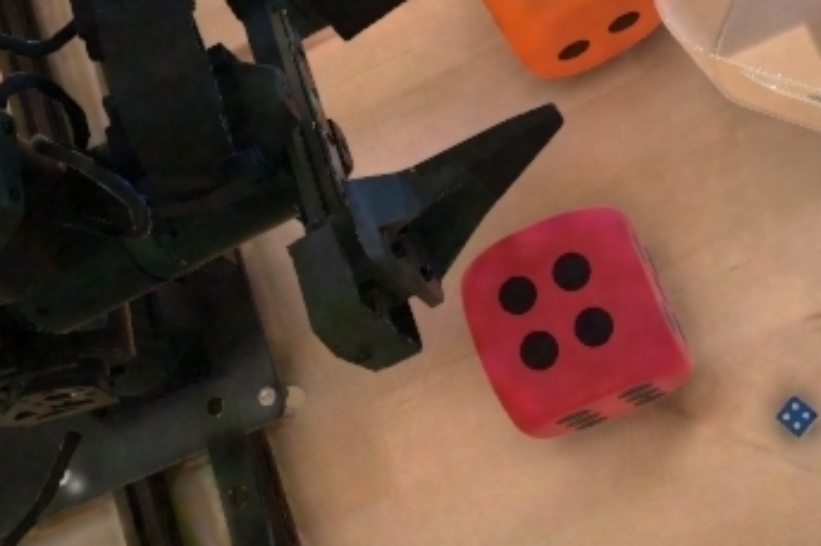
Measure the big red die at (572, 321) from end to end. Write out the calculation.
Physical span ≈ 8.9 cm
Endpoints: (479, 358), (663, 285)
Span in pixels = √((663 - 479)² + (358 - 285)²) = 198 px
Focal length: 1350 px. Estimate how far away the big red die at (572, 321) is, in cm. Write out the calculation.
Depth = focal length · physical span / span in pixels = 1350 · 8.9 / 198 = 60.7 cm
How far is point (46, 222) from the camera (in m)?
0.441
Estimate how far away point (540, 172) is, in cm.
67.5
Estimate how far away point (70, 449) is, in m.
0.664
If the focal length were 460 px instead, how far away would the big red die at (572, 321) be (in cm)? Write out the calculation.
Depth = focal length · physical span / span in pixels = 460 · 8.9 / 198 = 20.7 cm
